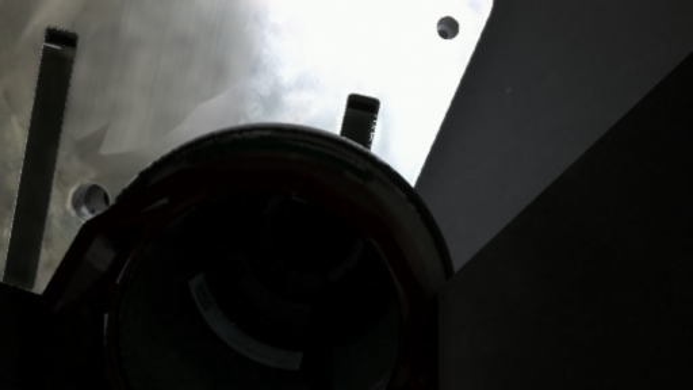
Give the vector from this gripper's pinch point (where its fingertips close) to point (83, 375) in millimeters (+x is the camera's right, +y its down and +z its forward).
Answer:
(-21, 2, -8)

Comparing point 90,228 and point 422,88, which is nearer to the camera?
point 90,228

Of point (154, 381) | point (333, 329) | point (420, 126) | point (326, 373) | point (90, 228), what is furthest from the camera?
point (420, 126)

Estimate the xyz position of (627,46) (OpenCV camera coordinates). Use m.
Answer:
(0.112, -0.059, 0.212)

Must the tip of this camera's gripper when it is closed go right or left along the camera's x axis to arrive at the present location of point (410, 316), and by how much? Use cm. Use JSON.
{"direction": "right", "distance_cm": 2.3}

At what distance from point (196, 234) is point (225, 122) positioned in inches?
2.08

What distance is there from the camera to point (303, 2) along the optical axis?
192 millimetres

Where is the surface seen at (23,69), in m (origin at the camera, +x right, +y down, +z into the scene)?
(-0.117, -0.046, 0.194)

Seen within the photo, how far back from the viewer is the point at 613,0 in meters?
0.211

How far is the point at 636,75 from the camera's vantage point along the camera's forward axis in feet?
0.699

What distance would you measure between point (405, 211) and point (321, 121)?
0.387ft

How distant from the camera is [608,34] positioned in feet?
0.695

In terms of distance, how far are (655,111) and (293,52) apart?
181mm

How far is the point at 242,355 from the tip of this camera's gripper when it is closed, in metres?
0.077

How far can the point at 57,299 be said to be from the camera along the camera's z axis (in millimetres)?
61

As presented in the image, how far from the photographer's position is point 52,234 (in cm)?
19.8

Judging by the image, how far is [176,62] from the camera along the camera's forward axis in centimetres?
19.3

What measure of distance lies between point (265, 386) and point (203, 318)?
27 mm

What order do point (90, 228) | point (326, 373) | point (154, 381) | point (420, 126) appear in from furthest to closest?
point (420, 126) > point (326, 373) > point (154, 381) > point (90, 228)

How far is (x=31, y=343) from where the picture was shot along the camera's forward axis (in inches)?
2.39

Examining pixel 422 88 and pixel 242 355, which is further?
pixel 422 88

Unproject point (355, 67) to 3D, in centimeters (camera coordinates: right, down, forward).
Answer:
(0.3, -4.6, 19.3)

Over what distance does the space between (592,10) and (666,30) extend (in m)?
0.031

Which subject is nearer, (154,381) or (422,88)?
(154,381)

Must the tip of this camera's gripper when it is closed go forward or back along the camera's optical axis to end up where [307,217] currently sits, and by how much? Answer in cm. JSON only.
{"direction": "forward", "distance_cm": 9.5}

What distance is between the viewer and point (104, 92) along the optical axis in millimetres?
194
